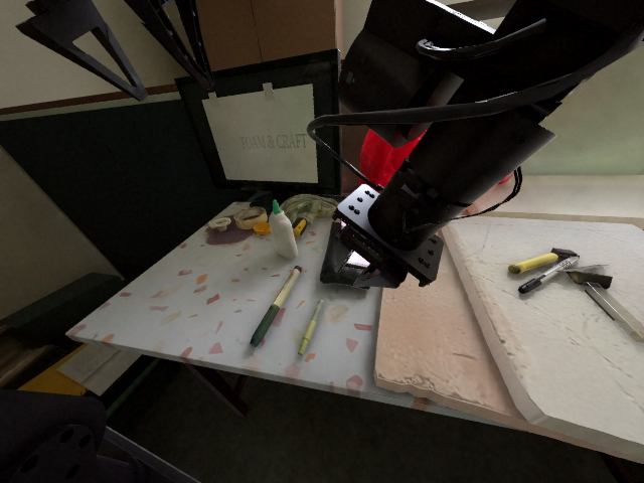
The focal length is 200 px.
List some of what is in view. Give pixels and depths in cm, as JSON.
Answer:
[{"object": "white glue bottle", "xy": [282, 240], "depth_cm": 39.8}, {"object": "translucent grey bar", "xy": [631, 326], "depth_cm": 20.1}, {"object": "yellow highlighter", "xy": [543, 258], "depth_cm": 28.2}]

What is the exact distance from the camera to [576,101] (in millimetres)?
475

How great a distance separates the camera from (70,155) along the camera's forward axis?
848 mm

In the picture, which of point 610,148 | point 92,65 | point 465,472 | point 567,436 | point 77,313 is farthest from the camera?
point 77,313

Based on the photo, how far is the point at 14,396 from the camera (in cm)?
10.3

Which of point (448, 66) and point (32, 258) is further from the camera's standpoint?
point (32, 258)

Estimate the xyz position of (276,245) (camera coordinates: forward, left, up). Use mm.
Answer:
(424, 98, -8)

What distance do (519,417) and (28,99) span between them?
2.027 metres

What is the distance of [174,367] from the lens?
0.853m

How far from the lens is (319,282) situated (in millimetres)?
361

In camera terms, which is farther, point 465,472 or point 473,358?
point 465,472

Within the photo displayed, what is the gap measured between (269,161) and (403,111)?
535 mm

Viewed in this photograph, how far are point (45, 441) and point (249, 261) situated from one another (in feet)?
1.075

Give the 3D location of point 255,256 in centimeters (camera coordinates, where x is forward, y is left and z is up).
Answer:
(44.0, 14.9, -3.2)

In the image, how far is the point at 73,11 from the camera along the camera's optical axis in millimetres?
182

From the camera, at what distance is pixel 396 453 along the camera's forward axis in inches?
24.61

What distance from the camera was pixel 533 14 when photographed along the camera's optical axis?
0.223 feet

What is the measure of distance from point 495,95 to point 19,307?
1875mm
